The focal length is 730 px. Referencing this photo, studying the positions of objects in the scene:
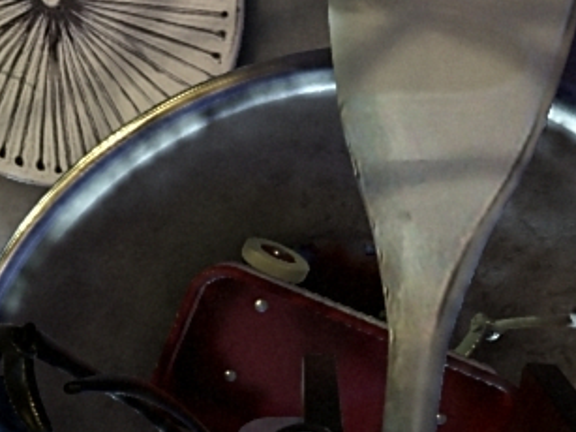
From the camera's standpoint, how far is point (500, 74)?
0.15m

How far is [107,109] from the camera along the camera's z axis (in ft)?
0.71

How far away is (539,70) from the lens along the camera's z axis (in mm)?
144

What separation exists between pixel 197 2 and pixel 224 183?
0.163ft

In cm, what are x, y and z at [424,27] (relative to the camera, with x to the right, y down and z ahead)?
(2.6, -3.5, 14.6)

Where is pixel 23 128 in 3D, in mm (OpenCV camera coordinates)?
(-76, -24, 216)

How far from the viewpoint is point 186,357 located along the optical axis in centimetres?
21.4

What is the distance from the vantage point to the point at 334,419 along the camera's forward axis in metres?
0.13

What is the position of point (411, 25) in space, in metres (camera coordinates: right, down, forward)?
(0.024, -0.036, 0.146)

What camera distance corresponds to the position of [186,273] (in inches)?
8.96

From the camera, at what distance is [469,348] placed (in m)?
0.22

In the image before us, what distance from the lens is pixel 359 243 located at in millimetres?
238

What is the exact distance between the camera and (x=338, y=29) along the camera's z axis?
14.6 cm
